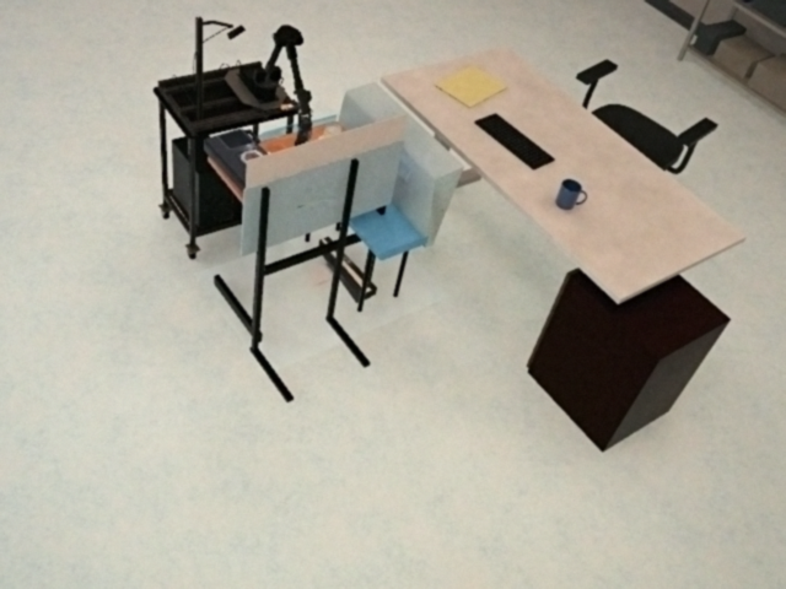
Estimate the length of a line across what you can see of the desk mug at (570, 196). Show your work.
True size ~ 11.7 cm
Edges: (564, 209), (578, 182)
Apparent size = sqrt((578 - 564)**2 + (209 - 182)**2) = 30 px
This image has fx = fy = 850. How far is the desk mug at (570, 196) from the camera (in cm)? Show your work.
Depth = focal length * true size / apparent size = 850 * 11.7 / 30 = 331.5 cm
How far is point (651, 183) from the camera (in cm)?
350.9
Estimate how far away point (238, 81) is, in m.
3.44
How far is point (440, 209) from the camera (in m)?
3.36
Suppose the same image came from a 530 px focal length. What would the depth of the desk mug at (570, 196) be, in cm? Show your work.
Depth = focal length * true size / apparent size = 530 * 11.7 / 30 = 206.7 cm
